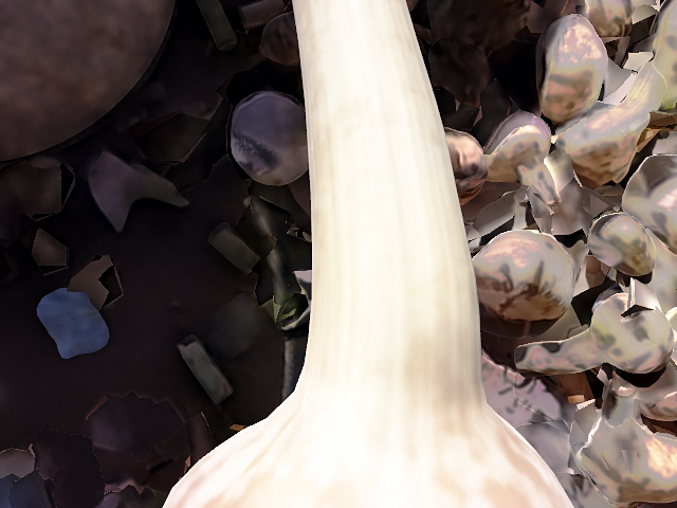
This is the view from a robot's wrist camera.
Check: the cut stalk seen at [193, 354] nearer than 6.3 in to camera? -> no
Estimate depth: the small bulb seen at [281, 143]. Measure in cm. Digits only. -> 33.0
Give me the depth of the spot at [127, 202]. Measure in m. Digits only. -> 0.371
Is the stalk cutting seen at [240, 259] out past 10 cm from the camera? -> yes
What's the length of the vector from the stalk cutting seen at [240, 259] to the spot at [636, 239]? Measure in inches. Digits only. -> 8.8
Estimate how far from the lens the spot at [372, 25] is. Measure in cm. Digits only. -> 8.9
